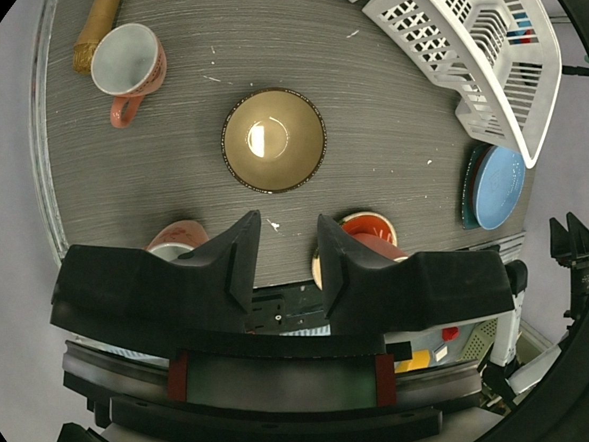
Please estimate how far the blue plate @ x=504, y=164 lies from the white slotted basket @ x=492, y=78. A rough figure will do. ~12 inches
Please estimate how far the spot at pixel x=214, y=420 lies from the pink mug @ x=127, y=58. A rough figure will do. ~13 inches
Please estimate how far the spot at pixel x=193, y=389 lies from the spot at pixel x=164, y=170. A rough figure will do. ~12 inches
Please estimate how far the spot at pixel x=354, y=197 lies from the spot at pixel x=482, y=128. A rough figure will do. ~10 inches
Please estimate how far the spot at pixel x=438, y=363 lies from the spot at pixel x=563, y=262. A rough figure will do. ~24 inches
